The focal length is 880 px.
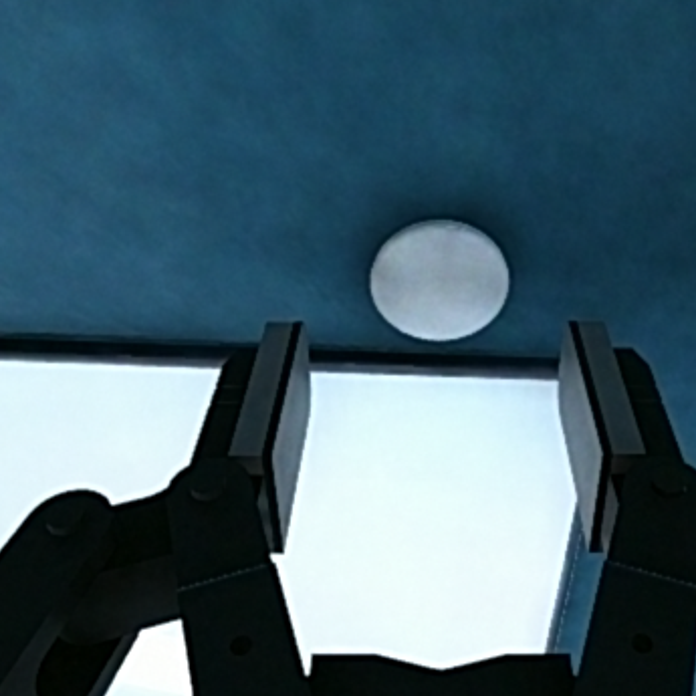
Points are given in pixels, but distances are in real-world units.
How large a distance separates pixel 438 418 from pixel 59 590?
4.33 inches

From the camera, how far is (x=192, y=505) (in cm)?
12.8

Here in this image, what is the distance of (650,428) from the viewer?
0.464 ft

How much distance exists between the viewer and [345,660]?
110 millimetres

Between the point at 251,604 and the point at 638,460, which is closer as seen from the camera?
the point at 251,604

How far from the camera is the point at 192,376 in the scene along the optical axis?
20.8 centimetres

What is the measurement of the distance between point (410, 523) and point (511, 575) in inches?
1.35

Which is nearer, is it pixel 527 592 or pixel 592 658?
pixel 592 658

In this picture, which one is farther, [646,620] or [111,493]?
[111,493]

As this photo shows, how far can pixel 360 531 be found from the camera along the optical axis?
23.7cm

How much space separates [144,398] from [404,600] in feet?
0.31

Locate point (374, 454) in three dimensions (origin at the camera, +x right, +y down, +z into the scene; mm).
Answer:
(7, 26, 220)

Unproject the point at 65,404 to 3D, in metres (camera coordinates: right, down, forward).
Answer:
(-0.065, 0.013, 0.216)

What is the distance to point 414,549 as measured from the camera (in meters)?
0.24

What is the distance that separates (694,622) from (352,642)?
17.7 centimetres

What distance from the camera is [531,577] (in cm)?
24.4

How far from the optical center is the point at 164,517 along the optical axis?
13.3cm
